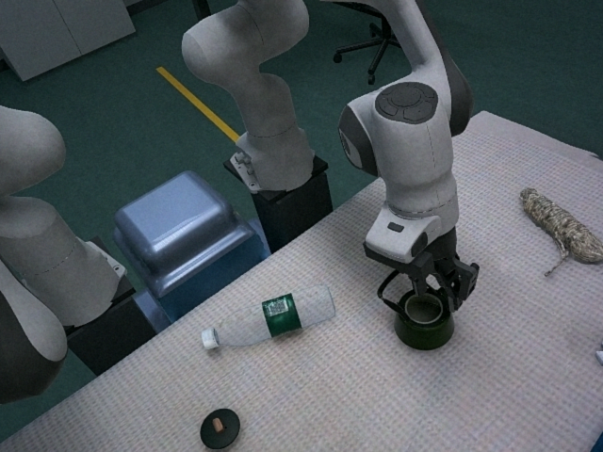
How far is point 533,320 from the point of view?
0.789 meters

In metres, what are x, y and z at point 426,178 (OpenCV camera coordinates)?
(0.141, -0.054, 0.551)

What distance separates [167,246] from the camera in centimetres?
104.0

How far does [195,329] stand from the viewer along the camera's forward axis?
0.902m

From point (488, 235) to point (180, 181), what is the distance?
0.695m

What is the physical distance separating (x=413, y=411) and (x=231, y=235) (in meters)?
0.568

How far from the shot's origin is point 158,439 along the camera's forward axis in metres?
0.770

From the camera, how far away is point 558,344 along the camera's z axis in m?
0.754

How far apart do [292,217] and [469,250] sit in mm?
417

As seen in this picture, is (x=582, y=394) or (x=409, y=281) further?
(x=409, y=281)

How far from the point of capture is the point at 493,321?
0.801 metres

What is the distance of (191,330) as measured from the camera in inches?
35.51

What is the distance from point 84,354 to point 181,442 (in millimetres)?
337

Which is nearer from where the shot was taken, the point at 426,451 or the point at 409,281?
the point at 426,451

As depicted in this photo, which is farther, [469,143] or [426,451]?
[469,143]

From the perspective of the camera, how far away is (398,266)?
2.019ft

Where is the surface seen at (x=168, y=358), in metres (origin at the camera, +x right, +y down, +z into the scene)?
(-0.232, 0.230, 0.869)

